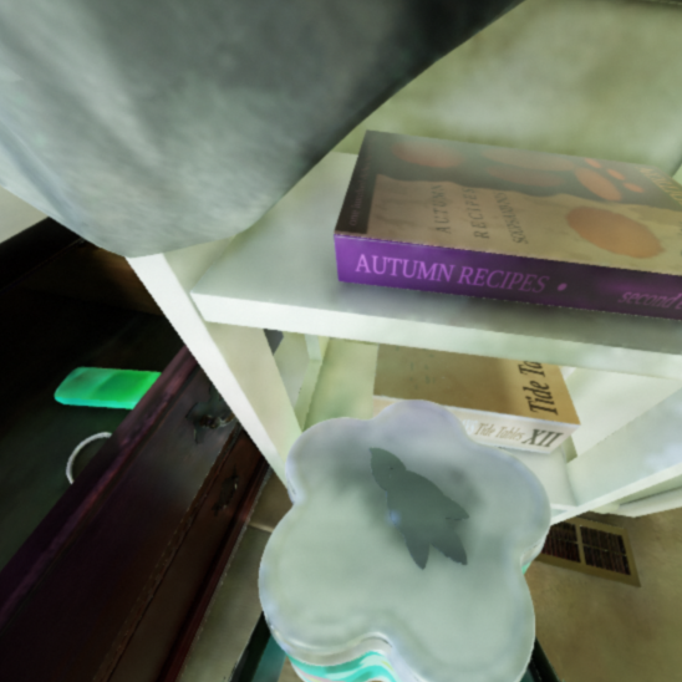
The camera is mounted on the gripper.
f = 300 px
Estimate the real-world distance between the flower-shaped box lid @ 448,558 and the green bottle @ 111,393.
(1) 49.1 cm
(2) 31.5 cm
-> (2)
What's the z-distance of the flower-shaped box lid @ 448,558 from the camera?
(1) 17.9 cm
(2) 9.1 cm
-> (2)
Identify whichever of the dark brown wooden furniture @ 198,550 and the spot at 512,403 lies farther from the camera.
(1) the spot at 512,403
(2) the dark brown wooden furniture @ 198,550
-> (2)
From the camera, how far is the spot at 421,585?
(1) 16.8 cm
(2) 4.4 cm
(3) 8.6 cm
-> (3)
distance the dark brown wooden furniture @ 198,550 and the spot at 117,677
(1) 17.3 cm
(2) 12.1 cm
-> (1)
